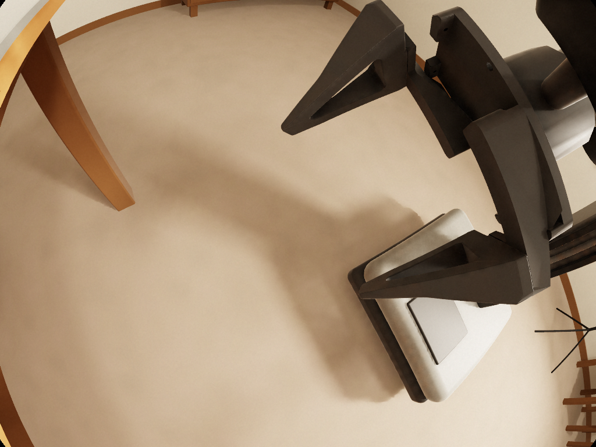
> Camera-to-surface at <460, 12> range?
Around 6.1 centimeters
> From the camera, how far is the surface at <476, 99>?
Around 9.1 centimeters
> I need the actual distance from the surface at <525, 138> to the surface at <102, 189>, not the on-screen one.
Around 81.2 centimeters
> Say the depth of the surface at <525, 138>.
Around 6.0 centimeters
